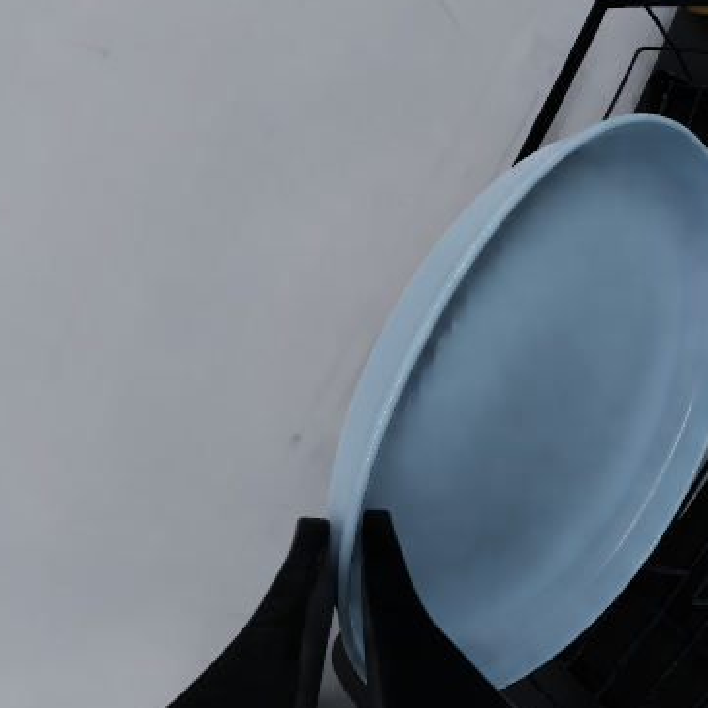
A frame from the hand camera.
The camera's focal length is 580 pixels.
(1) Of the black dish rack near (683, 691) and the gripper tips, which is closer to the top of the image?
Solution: the gripper tips
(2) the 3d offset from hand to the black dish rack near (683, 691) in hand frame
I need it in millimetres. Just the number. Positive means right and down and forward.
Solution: (192, 201, 58)
